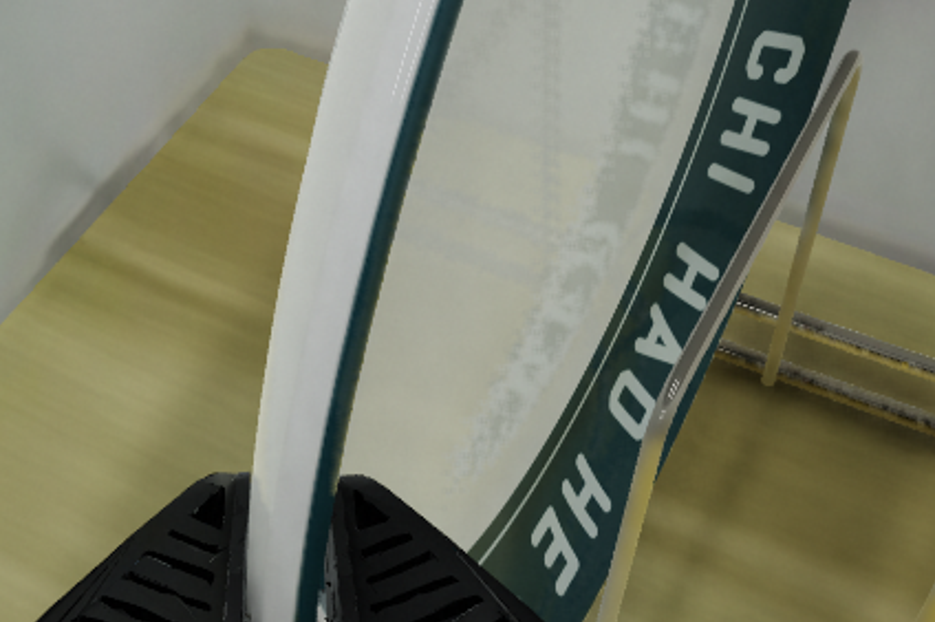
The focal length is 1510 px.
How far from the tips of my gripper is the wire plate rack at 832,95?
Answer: Approximately 12 cm
